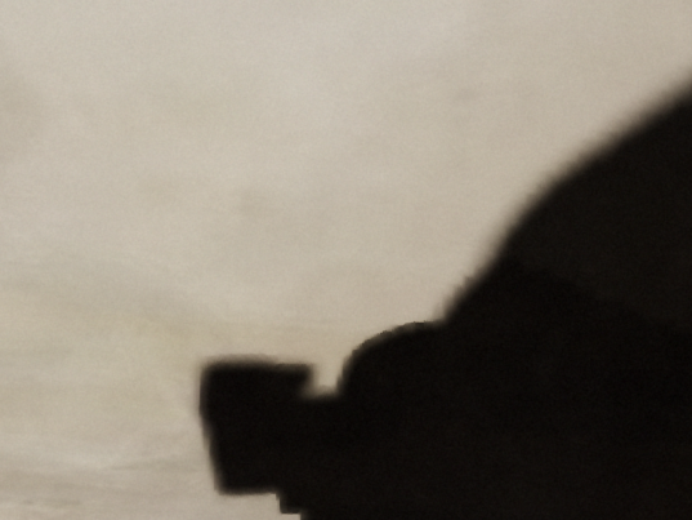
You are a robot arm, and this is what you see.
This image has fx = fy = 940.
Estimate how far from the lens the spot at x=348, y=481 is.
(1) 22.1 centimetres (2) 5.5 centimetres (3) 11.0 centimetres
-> 1
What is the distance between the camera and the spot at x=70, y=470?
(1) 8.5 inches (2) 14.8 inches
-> 1
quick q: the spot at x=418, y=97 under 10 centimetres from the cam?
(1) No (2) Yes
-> 1
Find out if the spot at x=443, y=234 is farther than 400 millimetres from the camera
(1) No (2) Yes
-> 1
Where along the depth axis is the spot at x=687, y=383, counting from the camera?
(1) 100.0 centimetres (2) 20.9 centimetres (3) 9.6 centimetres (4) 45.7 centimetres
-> 2
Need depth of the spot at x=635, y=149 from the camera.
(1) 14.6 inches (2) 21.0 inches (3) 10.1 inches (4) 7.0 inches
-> 4
